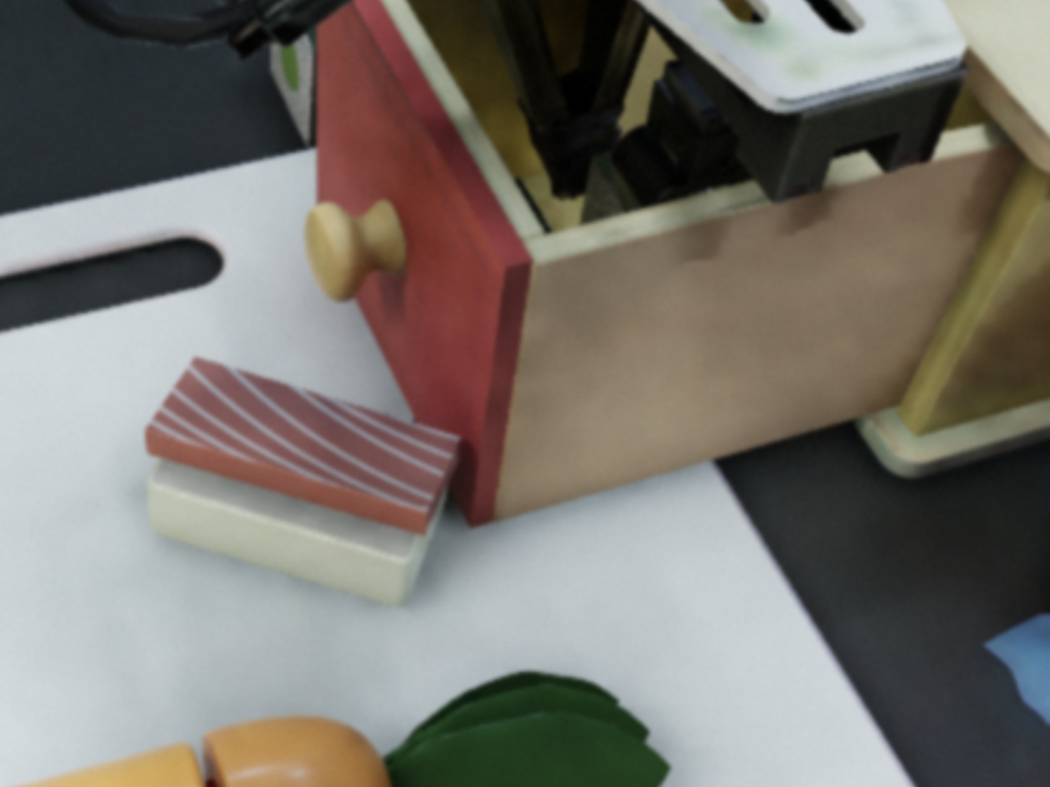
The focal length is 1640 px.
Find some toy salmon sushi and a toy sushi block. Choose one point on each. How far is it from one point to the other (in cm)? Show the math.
Toy salmon sushi: pixel (352, 464), depth ≈ 37.6 cm
Toy sushi block: pixel (254, 520), depth ≈ 38.2 cm
Offset across the image ≈ 2.6 cm
Depth offset = 38.2 - 37.6 = 0.6 cm
Distance = √(offset across the image² + depth offset²) = √(2.6² + 0.6²) = 2.7 cm
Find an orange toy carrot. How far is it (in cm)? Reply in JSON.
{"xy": [487, 765], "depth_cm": 33.9}
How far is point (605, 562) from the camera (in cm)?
40.2
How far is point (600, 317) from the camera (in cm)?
35.3
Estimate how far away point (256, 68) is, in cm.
51.1
